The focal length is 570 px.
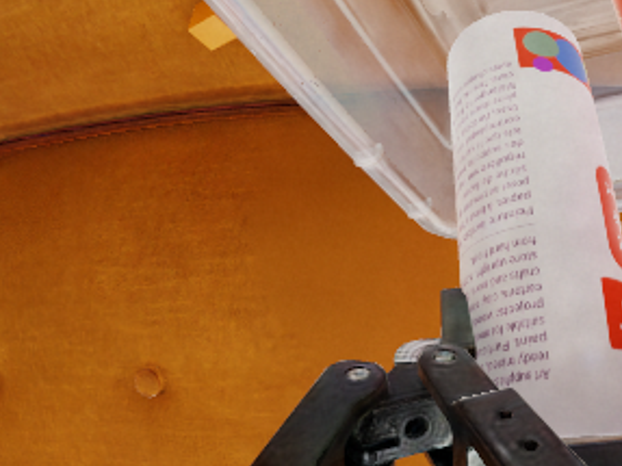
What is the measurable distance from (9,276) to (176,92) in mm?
218

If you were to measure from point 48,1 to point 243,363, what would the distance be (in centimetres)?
30.7

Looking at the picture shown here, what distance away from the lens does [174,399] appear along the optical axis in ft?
1.421

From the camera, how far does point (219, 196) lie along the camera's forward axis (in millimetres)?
430

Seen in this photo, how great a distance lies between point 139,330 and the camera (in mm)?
436

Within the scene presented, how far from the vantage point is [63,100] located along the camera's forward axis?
48.6 centimetres

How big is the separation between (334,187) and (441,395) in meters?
0.325

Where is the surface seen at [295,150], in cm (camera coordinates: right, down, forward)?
(-1.2, -6.3, 43.4)

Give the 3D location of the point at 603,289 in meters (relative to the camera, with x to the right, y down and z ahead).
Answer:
(0.071, 0.014, 0.126)

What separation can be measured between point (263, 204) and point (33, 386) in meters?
0.268

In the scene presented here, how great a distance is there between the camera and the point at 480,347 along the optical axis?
13.6cm

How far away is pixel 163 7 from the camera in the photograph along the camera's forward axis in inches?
14.90

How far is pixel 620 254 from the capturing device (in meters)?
0.135

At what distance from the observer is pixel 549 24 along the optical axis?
0.168 meters

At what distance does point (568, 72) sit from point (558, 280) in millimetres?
73

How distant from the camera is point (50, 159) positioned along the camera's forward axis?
486mm

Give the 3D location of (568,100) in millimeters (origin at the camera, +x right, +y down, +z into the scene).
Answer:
(75, -40, 153)
